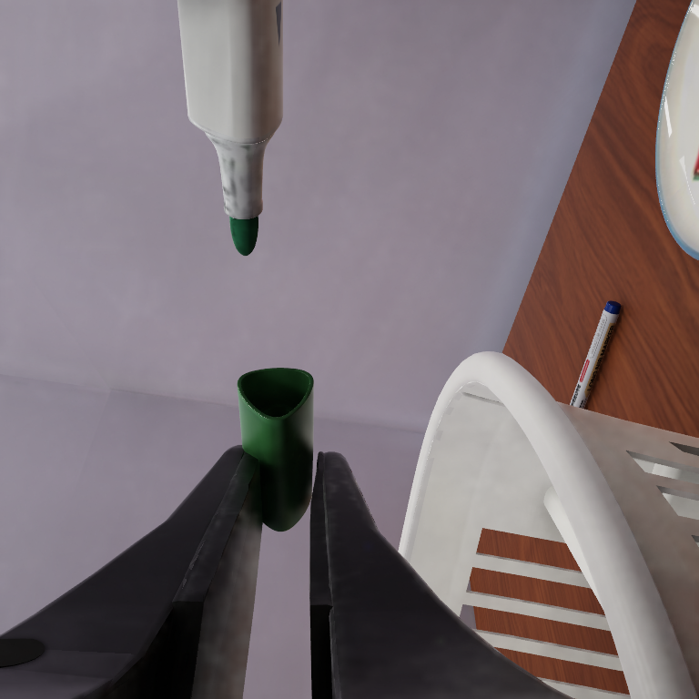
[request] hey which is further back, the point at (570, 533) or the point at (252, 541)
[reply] the point at (570, 533)
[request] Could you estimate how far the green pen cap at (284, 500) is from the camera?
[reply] about 5.5 inches
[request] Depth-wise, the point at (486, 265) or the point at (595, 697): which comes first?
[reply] the point at (595, 697)
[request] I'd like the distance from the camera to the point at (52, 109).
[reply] about 28.9 inches
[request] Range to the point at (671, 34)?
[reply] about 21.5 inches
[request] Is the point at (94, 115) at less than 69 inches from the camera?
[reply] yes
